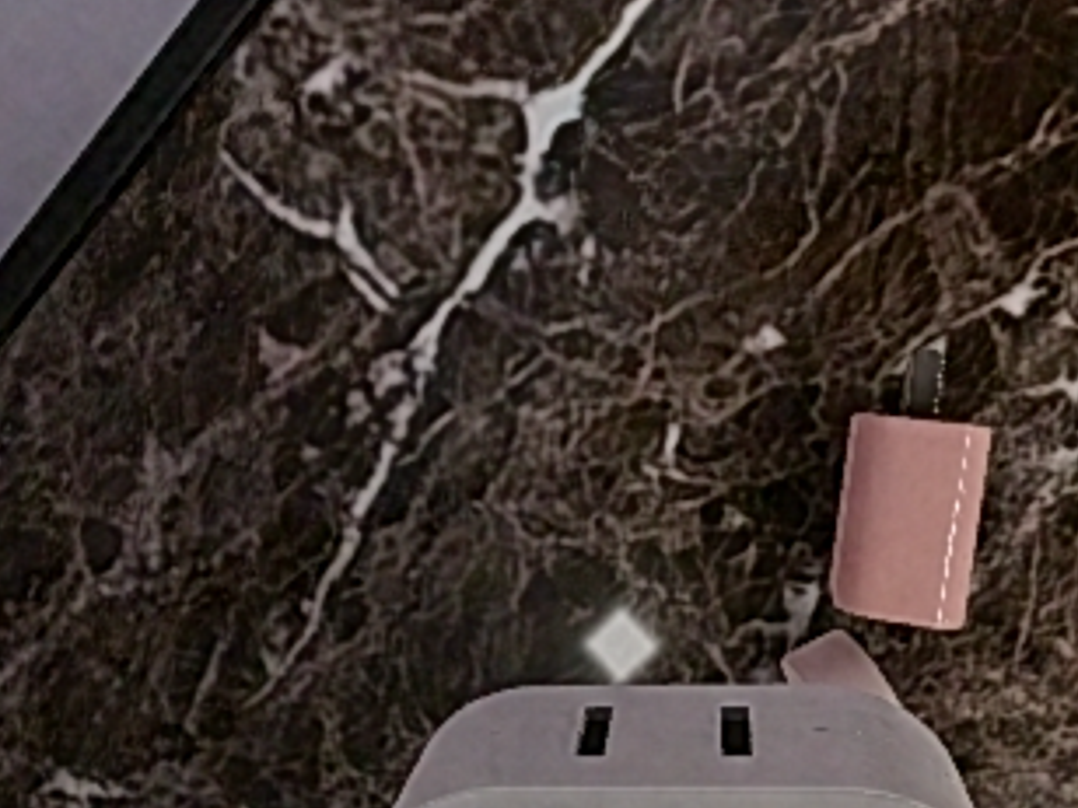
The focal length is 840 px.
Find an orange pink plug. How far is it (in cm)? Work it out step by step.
Location: (901, 494)
Edge pixels: (893, 622), (932, 349)
Apparent size = √((932 − 893)² + (622 − 349)²) = 276 px
Real size ≈ 6.0 cm
Depth = focal length × real size ÷ apparent size = 840 × 6.0 ÷ 276 = 18.3 cm
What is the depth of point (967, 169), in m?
0.206
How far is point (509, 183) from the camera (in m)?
0.229
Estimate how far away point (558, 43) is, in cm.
22.4
